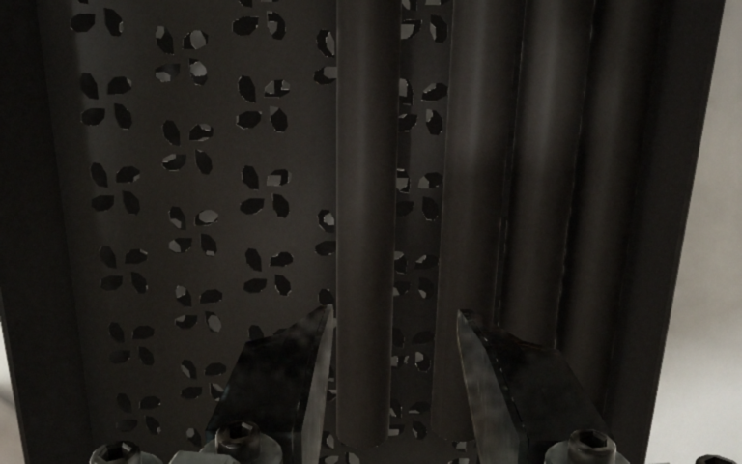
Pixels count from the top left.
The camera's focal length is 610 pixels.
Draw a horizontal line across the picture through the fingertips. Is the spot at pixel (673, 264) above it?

Yes.

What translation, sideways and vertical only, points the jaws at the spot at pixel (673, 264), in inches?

Right by 3.1 inches; up by 0.1 inches.

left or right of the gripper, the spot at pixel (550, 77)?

Right.

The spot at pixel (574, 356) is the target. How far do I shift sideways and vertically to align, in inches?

Right by 2.4 inches; down by 1.5 inches.

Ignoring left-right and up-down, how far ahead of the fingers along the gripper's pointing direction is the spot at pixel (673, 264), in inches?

1.4 inches.

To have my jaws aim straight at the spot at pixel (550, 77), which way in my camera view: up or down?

Up.

